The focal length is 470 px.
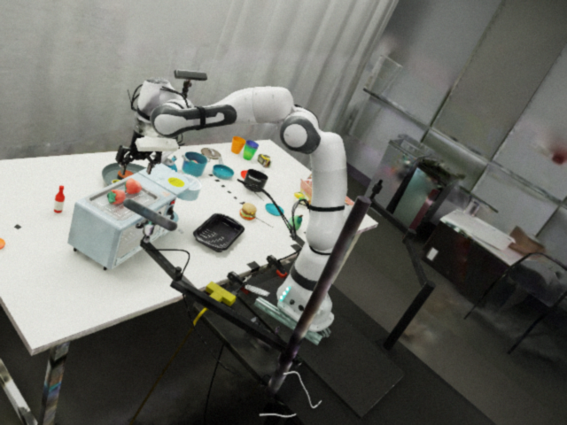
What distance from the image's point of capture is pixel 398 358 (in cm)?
172.7

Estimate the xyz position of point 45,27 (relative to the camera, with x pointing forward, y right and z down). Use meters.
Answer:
(1.960, -0.986, -0.766)

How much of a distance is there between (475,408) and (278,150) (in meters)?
1.807

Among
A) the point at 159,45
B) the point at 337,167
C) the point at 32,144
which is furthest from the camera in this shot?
the point at 159,45

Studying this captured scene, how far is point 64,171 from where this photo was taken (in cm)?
194.8

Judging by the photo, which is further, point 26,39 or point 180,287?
point 26,39

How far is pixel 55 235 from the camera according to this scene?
162.6cm

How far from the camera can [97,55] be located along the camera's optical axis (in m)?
2.188

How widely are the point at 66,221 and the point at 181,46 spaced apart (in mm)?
1222

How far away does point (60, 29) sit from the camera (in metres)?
2.007

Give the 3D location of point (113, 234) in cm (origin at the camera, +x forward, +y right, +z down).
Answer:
(148.1, -53.1, 6.8)

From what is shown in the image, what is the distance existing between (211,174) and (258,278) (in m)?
0.756

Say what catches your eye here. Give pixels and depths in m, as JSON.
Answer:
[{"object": "teal shallow pan", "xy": [218, 172], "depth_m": 2.415}, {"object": "teal pot", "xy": [189, 169], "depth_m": 2.264}, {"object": "black baking tray", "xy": [215, 225], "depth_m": 2.024}]

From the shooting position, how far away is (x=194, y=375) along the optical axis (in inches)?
90.12

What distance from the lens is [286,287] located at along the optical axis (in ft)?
5.331

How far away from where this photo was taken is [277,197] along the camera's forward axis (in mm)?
2437

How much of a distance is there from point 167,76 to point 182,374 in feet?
5.058

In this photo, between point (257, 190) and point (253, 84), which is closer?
point (257, 190)
